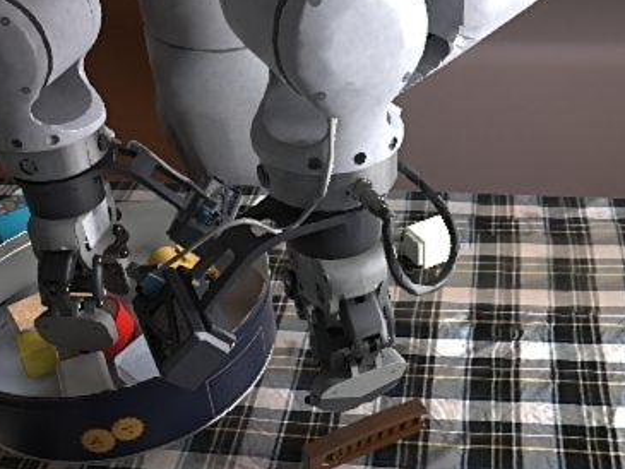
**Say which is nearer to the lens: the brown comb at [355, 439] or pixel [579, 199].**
the brown comb at [355, 439]

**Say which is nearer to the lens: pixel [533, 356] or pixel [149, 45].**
pixel [533, 356]

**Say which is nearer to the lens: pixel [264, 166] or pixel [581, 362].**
pixel [264, 166]

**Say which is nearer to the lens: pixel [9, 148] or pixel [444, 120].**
pixel [9, 148]

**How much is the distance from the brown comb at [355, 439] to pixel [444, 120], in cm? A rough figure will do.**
155 cm

